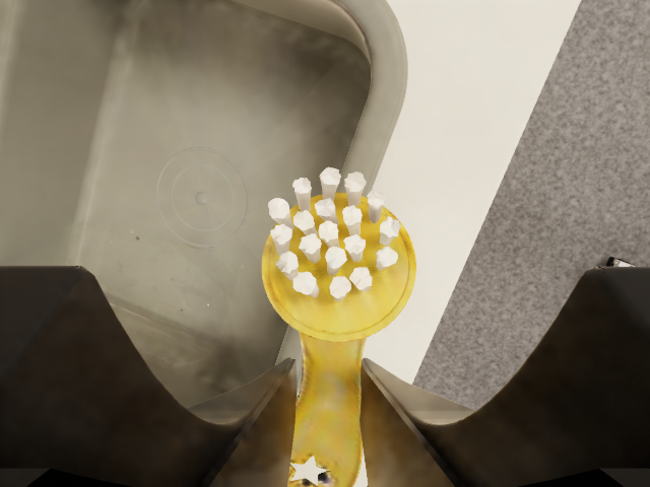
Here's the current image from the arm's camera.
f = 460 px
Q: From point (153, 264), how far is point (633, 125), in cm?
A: approximately 76.9 cm
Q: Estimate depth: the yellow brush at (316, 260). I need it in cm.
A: approximately 12.1 cm
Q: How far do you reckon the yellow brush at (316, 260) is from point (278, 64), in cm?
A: approximately 16.6 cm
